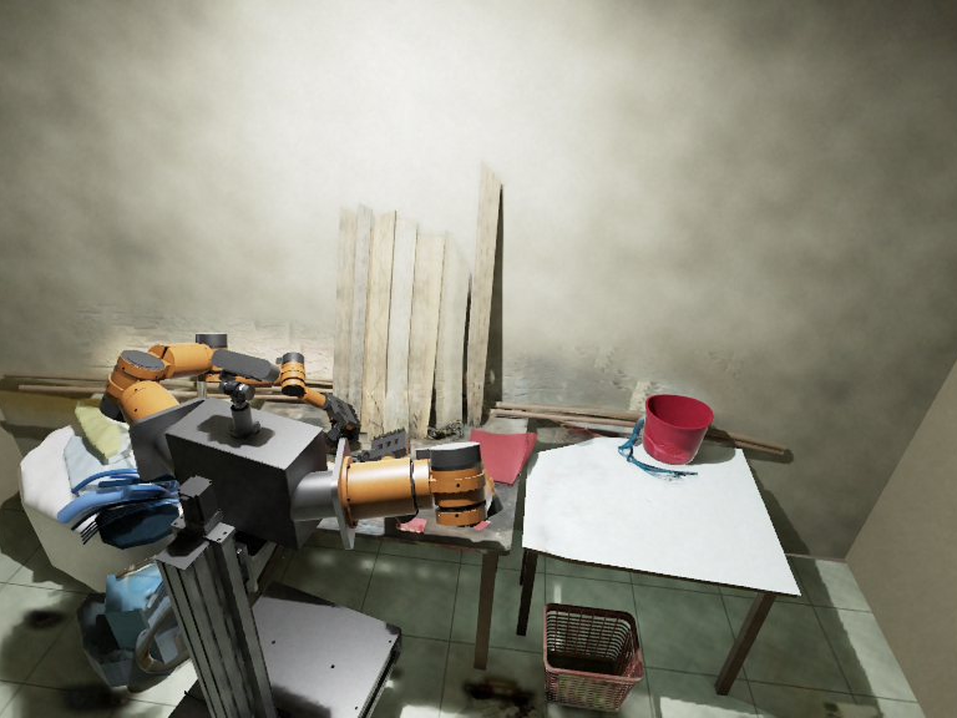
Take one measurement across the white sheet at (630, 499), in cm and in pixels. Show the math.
True size ≈ 87.8 cm
Edges: (527, 483), (771, 522)
Size in the image = √((771 − 527)² + (522 − 483)²) = 247 px
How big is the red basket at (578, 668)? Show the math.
True size ≈ 35.5 cm
Edges: (543, 657), (641, 657)
Size in the image = 641 − 543 = 98 px
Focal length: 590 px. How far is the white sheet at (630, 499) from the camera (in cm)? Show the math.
Depth = focal length × true size ÷ size in the image = 590 × 87.8 ÷ 247 = 209.7 cm
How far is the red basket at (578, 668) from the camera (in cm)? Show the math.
Depth = focal length × true size ÷ size in the image = 590 × 35.5 ÷ 98 = 213.7 cm
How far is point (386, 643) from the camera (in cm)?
200.9
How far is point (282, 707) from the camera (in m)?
1.82
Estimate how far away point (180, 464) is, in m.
1.43
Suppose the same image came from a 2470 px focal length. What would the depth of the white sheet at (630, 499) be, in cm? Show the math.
Depth = focal length × true size ÷ size in the image = 2470 × 87.8 ÷ 247 = 878.0 cm
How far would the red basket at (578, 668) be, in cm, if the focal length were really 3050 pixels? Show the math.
Depth = focal length × true size ÷ size in the image = 3050 × 35.5 ÷ 98 = 1104.8 cm
